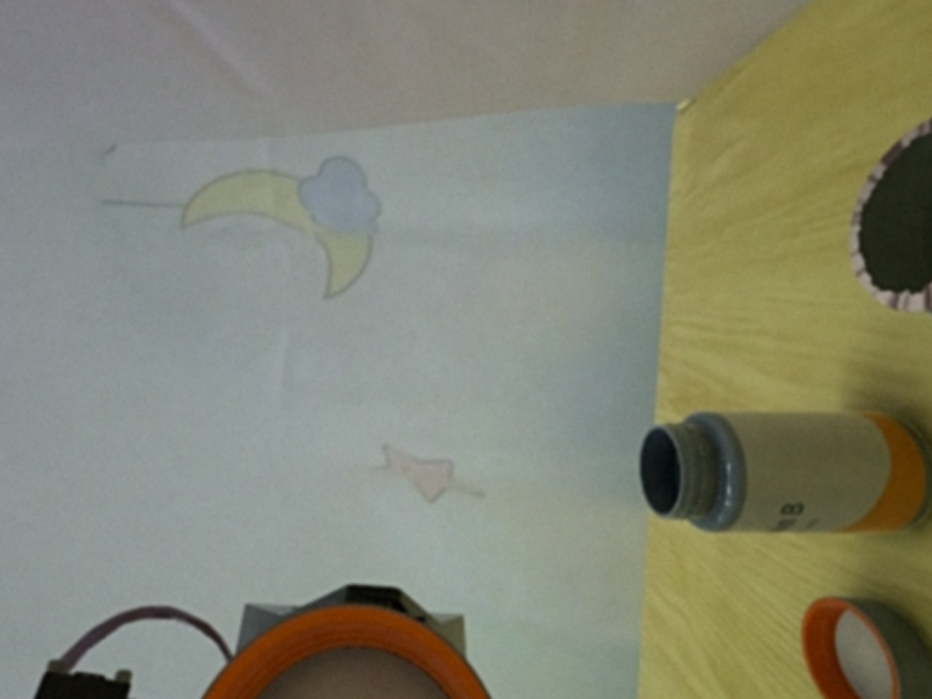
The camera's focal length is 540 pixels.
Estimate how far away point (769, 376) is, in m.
0.301
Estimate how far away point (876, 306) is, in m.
0.233
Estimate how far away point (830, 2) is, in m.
0.258
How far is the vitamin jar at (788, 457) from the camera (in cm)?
21.7
